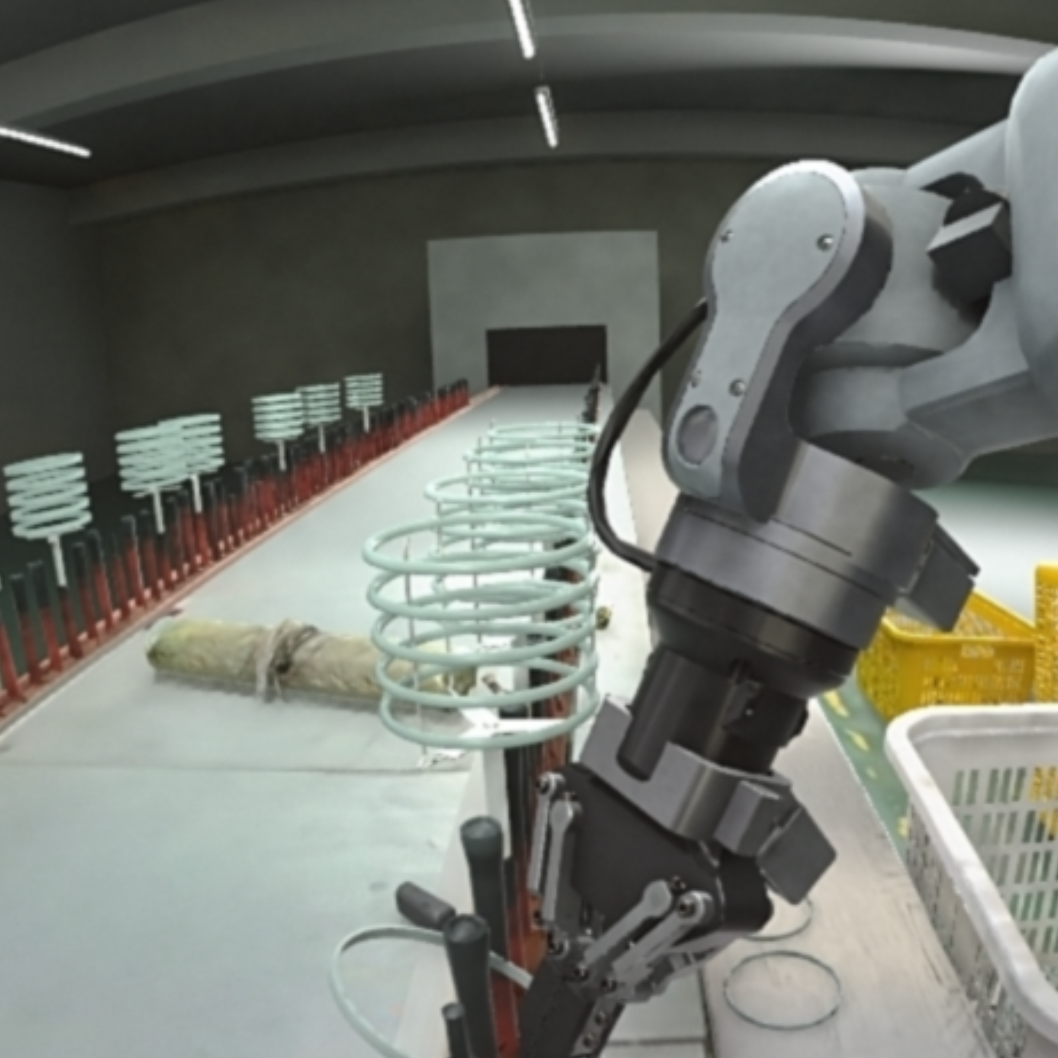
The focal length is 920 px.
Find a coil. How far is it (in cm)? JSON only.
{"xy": [523, 736], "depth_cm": 40.7}
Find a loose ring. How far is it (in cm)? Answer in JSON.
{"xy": [346, 1008], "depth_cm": 31.0}
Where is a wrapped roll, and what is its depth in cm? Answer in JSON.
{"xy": [291, 640], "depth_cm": 97.3}
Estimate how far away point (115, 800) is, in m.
0.770
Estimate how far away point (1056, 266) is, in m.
0.172
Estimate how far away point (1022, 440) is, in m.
0.230
